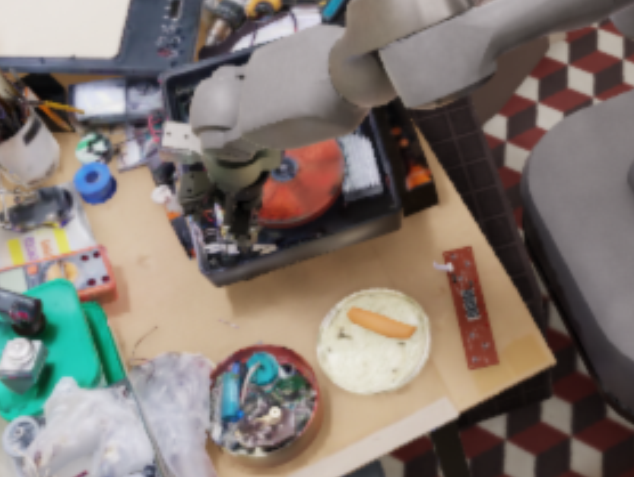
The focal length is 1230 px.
Query: How far from point 366,172 is the translucent plastic bag at pixel 160,389 in feet?
Result: approximately 1.3 ft
Query: what depth is point 482,293 at
Use feet.
Result: approximately 5.2 ft
Query: camera distance: the appliance top panel at pixel 67,21 less than point 366,172? Reply YES or NO.
Result: NO
Query: does the translucent plastic bag at pixel 160,389 exceed 10 ft in distance from the camera
Reply YES or NO.
Result: NO
Query: Which lies at the greater depth: point 67,464 or point 21,220?
Result: point 21,220
